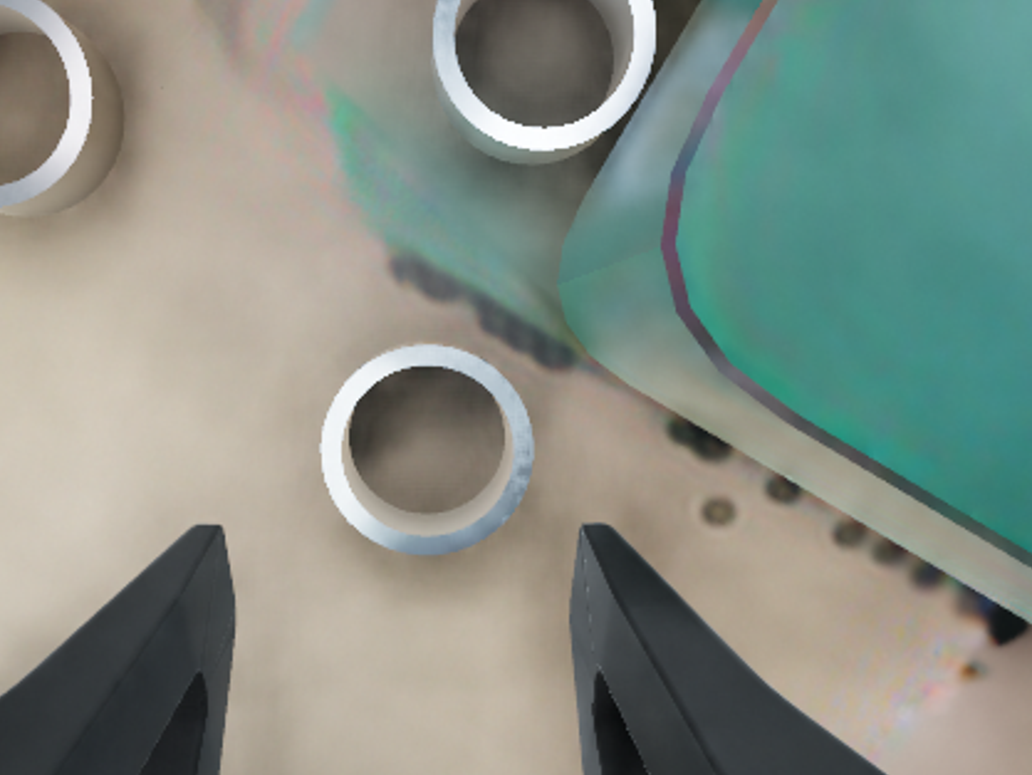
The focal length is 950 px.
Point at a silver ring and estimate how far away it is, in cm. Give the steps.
Position in the image: (446, 531)
Edge pixels: (352, 524), (502, 375)
Apparent span = √((502 − 352)² + (524 − 375)²) = 211 px
Actual span ≈ 2.3 cm
Depth = focal length × actual span / apparent span = 950 × 2.3 / 211 = 10.4 cm
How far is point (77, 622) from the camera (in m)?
0.119
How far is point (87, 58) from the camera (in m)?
0.102
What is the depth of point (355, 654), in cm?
11.9
